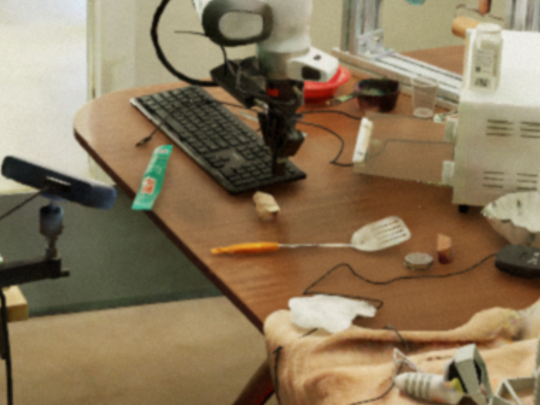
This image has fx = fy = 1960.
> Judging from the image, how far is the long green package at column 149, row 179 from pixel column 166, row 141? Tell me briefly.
Estimated: 0.19 meters.
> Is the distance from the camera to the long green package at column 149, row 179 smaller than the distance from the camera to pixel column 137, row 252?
Yes.
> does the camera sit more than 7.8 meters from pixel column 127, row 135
No.
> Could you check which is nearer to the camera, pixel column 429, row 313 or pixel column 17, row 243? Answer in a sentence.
It's pixel column 429, row 313.
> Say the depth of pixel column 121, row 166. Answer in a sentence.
It's about 3.34 meters away.
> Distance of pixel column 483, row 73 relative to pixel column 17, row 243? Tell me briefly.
approx 1.95 meters
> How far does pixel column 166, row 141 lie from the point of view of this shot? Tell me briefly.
Close to 3.45 meters.
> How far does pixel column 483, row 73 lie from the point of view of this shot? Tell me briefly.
Looks like 3.12 meters.
